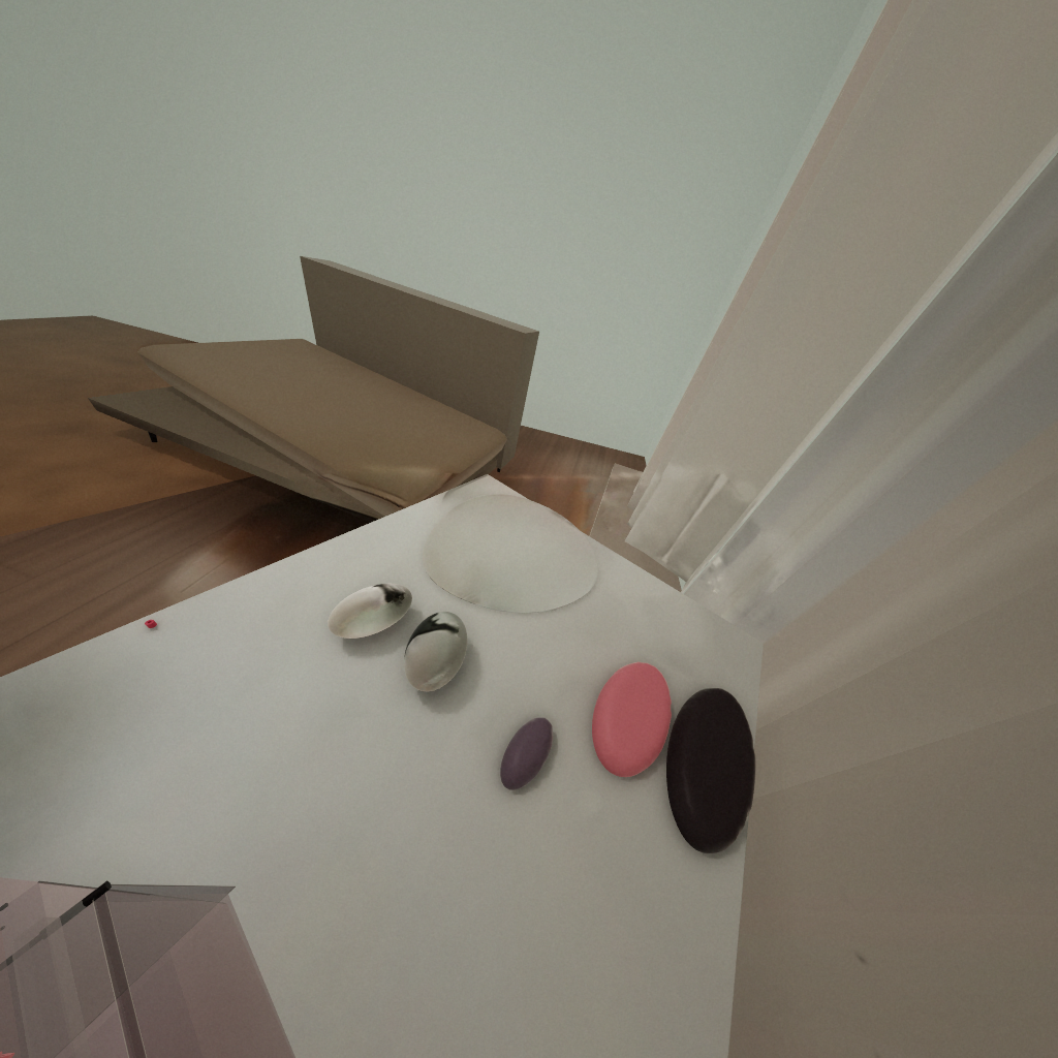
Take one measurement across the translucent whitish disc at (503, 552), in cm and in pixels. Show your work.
Actual span ≈ 22.8 cm
Endpoints: (433, 529), (595, 583)
Apparent span = √((595 - 433)² + (583 - 529)²) = 171 px
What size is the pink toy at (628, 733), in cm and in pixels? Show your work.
Actual span ≈ 9.9 cm
Endpoints: (620, 776), (642, 662)
Apparent span = √((642 - 620)² + (776 - 662)²) = 116 px
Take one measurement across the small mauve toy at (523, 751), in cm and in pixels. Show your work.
Actual span ≈ 3.0 cm
Endpoints: (508, 744), (544, 762)
Apparent span = √((544 - 508)² + (762 - 744)²) = 40 px
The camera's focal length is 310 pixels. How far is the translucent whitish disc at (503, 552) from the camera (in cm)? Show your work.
Depth = focal length · actual span / apparent span = 310 · 22.8 / 171 = 41.3 cm
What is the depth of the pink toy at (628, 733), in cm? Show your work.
Depth = focal length · actual span / apparent span = 310 · 9.9 / 116 = 26.5 cm
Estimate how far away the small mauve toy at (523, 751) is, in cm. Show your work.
Depth = focal length · actual span / apparent span = 310 · 3.0 / 40 = 23.2 cm
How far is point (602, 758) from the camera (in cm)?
25.0
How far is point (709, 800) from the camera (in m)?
0.23
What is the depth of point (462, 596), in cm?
34.5
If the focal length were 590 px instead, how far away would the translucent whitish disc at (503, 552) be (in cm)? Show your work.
Depth = focal length · actual span / apparent span = 590 · 22.8 / 171 = 78.7 cm
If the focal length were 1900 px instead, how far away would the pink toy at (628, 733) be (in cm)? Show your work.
Depth = focal length · actual span / apparent span = 1900 · 9.9 / 116 = 162.2 cm
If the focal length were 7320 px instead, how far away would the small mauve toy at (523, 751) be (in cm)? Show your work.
Depth = focal length · actual span / apparent span = 7320 · 3.0 / 40 = 549.0 cm
